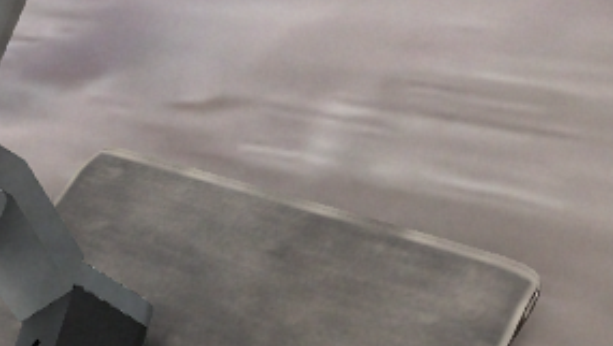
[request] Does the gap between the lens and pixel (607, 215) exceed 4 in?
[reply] Yes
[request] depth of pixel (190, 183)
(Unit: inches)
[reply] 11.4 in
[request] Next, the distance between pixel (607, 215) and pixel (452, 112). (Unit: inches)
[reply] 1.7 in
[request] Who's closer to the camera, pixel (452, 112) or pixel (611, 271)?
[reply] Pixel (611, 271)
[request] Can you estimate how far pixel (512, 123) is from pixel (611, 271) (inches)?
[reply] 1.7 in
